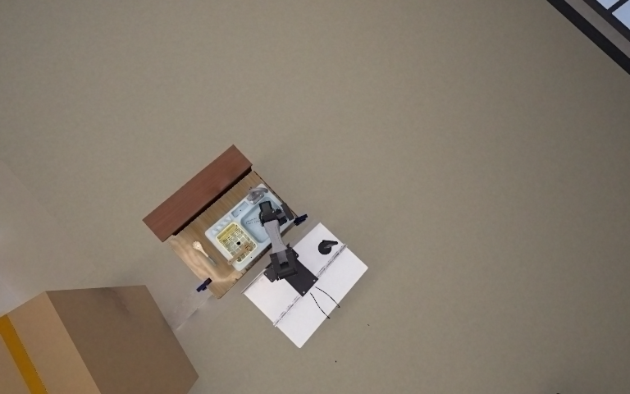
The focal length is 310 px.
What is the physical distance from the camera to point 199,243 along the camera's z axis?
5.396 ft

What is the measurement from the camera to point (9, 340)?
1.255 meters

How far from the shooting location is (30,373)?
4.069 feet

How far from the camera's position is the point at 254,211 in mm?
1703

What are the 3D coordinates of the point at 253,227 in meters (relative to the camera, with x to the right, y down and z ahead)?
(-0.331, 0.164, 1.683)

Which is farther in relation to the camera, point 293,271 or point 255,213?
point 255,213

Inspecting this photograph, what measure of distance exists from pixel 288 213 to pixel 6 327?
1223 mm

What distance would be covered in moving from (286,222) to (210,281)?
0.488 metres

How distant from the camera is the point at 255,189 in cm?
148.4

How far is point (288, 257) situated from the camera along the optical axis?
125.6 cm

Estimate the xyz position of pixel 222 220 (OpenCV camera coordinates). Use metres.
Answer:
(-0.474, 0.120, 1.616)

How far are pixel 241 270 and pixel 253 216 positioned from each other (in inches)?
11.45

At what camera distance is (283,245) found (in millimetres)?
1283

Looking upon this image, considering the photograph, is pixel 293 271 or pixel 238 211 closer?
pixel 293 271

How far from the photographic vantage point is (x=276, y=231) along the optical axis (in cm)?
134.2

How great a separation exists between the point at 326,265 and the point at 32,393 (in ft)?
4.313

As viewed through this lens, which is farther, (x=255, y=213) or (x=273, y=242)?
(x=255, y=213)
